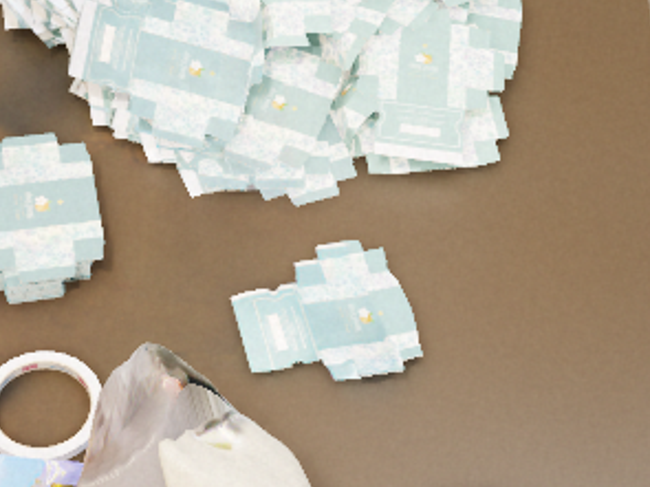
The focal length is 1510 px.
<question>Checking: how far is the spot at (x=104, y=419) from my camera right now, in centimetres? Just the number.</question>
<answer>103.6</answer>
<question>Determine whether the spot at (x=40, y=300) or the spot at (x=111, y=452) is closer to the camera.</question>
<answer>spot at (x=111, y=452)</answer>
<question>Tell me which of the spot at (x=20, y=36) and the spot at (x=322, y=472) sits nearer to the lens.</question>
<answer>spot at (x=322, y=472)</answer>
